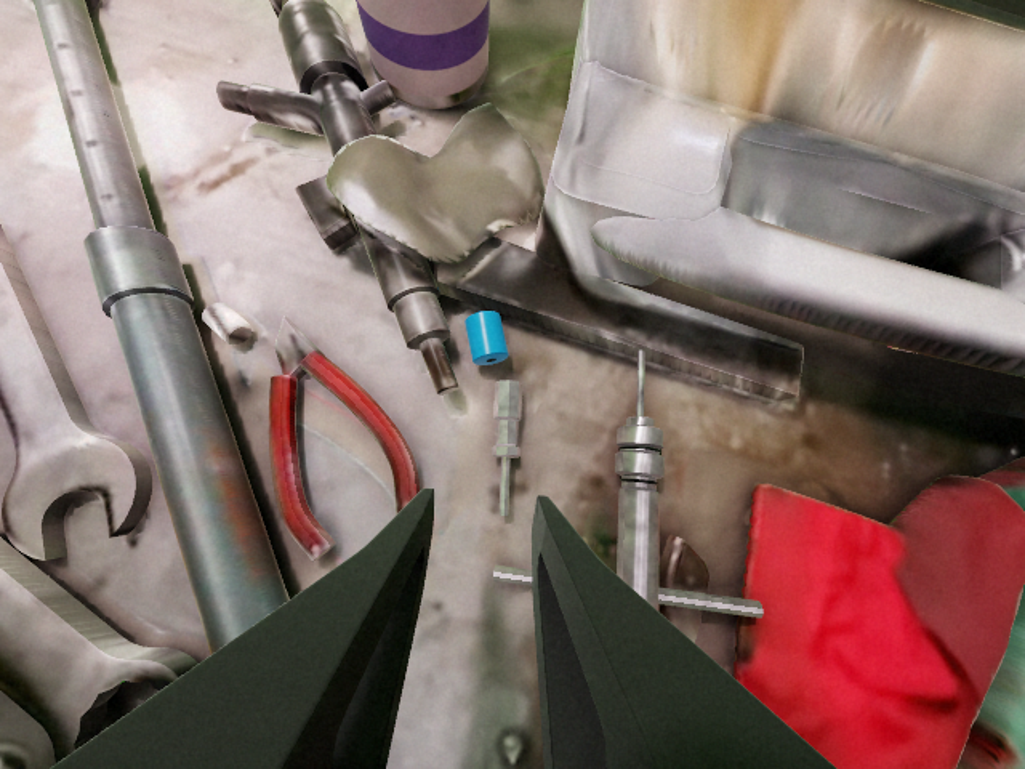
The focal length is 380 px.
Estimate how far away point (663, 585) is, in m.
0.16
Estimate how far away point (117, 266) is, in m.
0.15
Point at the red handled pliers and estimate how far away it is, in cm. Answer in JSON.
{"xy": [287, 481], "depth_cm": 15.4}
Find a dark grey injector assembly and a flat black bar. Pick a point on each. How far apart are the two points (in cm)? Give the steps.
Dark grey injector assembly: pixel (301, 28), depth ≈ 17.6 cm
Flat black bar: pixel (771, 356), depth ≈ 18.1 cm
Difference across the image ≈ 26.8 cm
Depth difference = 18.1 - 17.6 = 0.5 cm
Distance = √(difference across the image² + depth difference²) = √(26.8² + 0.5²) = 26.8 cm
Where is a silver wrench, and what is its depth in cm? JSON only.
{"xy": [45, 433], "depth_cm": 15.2}
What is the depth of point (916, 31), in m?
0.11
